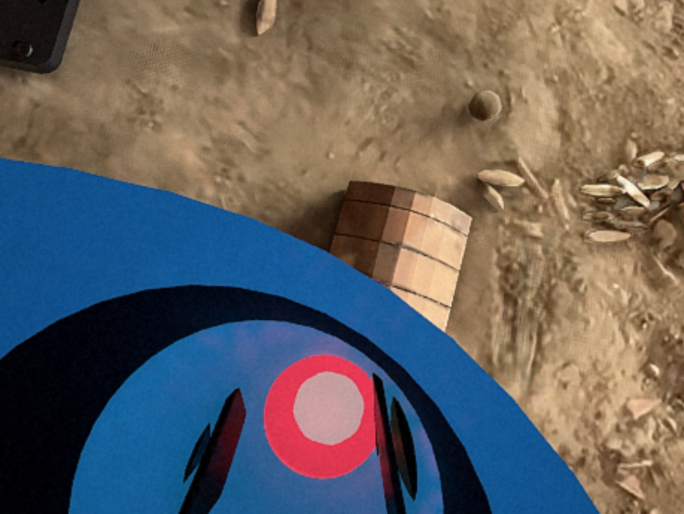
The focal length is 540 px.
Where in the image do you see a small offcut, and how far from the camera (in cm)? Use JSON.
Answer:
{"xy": [268, 18], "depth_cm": 31.7}

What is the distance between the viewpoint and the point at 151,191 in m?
0.017

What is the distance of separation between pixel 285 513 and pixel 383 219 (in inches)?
8.31

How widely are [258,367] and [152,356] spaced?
44 mm

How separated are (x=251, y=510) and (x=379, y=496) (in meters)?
0.018

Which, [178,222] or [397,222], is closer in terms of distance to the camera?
[178,222]

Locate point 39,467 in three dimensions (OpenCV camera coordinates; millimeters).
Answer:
(-20, 14, 36)

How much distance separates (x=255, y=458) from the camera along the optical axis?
9.1 cm

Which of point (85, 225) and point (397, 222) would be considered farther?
point (397, 222)

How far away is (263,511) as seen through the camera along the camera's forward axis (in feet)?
0.260

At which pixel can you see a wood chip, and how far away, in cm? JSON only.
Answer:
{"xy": [502, 181], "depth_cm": 31.3}

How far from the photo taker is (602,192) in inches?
12.50

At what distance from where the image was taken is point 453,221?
29.3 cm

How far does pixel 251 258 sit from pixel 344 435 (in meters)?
0.103

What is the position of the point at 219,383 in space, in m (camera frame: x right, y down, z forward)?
(-0.017, 0.018, 0.075)

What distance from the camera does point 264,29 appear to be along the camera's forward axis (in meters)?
0.317

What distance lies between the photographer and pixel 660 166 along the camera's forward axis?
322 millimetres

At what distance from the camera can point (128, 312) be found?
30 millimetres

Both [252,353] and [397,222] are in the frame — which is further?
[397,222]
